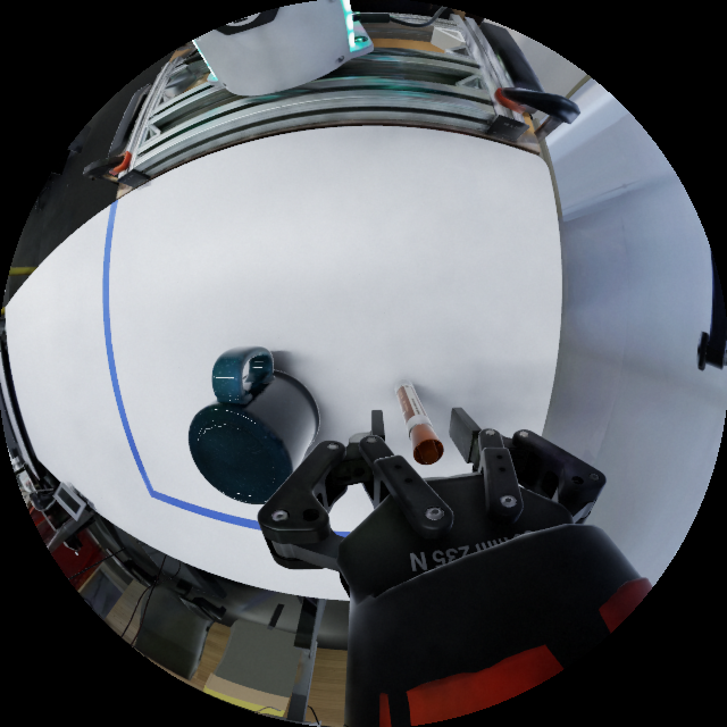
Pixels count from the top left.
(1) camera to pixel (445, 369) longer than camera to the dark teal mug at (239, 460)? Answer yes or no.
Solution: yes
(2) Which is at less depth: the orange brown marker at (410, 411) or pixel (333, 423)?
Solution: orange brown marker at (410, 411)
(3) What's the camera's distance to pixel (353, 159)? (Unit: centimetres)
Solution: 19.5
(4) How far away does pixel (197, 536) sit from the point where this was shot? (Unit: centimetres)
Solution: 32.7
(5) Is pixel (474, 300) less than 10 cm from the camera? Answer yes or no.
Solution: no
(6) what is distance of pixel (183, 237) to the camera
(Unit: centimetres)
Solution: 21.4
(7) If I'm looking through this camera, how far away is pixel (451, 282)? (Unit: centimetres)
Solution: 22.2
